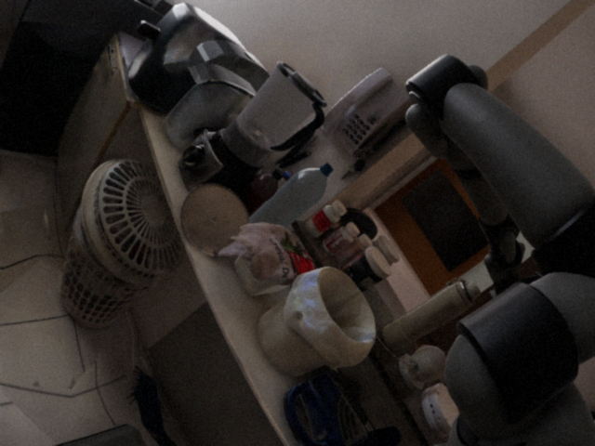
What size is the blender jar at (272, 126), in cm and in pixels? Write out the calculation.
Real size ≈ 26.0 cm
Edges: (245, 162), (309, 81)
Size in the image = √((309 − 245)² + (162 − 81)²) = 103 px
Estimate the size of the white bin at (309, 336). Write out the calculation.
Real size ≈ 26.1 cm
Edges: (257, 331), (371, 310)
Size in the image = √((371 − 257)² + (331 − 310)²) = 116 px
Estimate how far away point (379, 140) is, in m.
0.74
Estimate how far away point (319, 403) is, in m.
0.55
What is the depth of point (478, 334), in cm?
17.0
